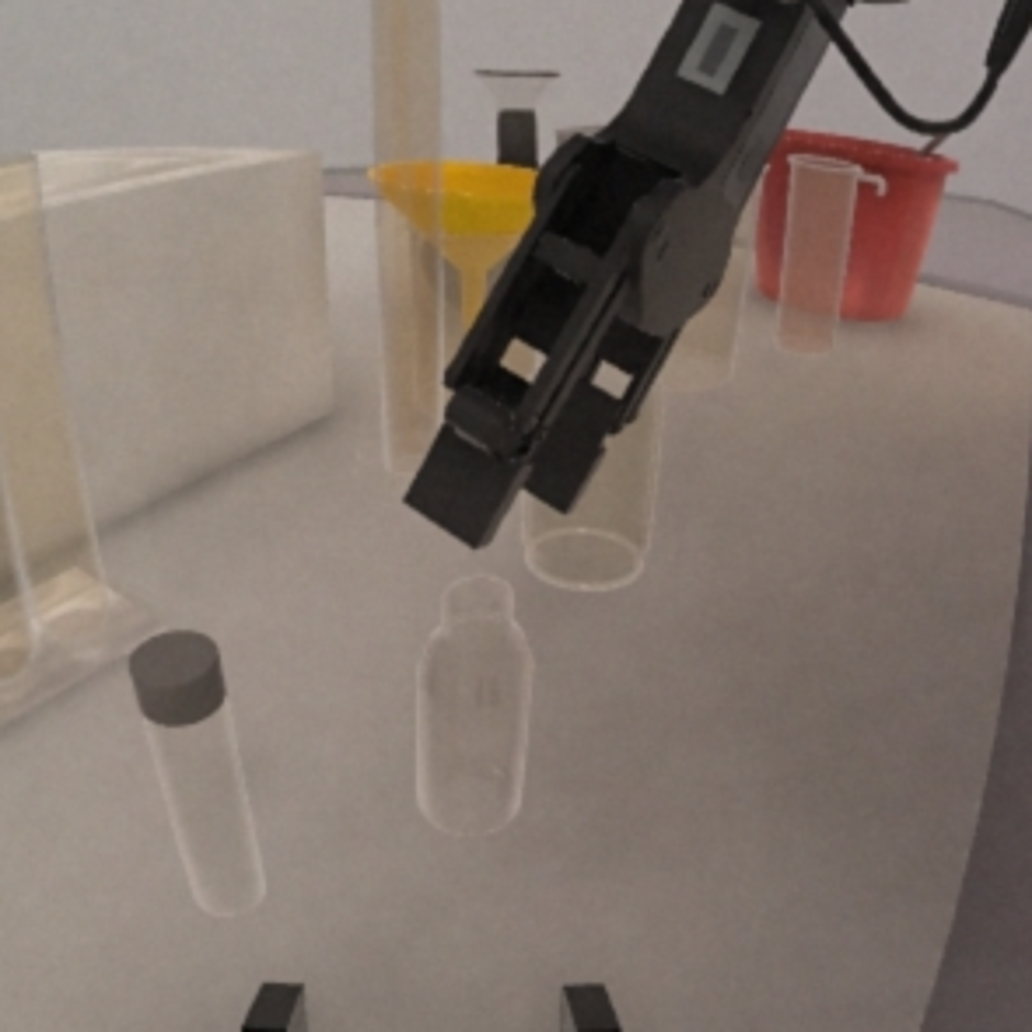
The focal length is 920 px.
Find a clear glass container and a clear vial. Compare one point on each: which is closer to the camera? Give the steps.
Clear glass container: pixel (460, 753), depth ≈ 23.6 cm
Clear vial: pixel (204, 844), depth ≈ 20.8 cm
Depths: 20.8 < 23.6
Closer to the camera: clear vial
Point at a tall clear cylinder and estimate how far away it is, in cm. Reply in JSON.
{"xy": [400, 250], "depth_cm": 40.2}
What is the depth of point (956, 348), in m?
0.672
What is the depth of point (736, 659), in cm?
32.4
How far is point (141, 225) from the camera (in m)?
0.383
